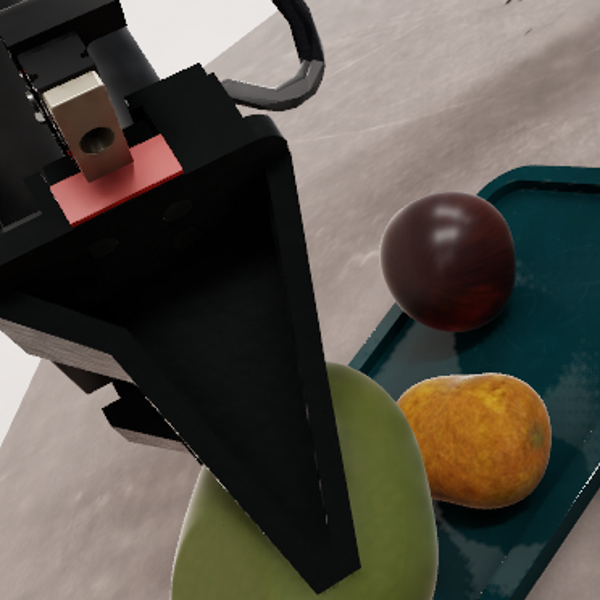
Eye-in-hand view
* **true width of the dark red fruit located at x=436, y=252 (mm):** 63
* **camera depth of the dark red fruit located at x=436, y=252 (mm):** 317
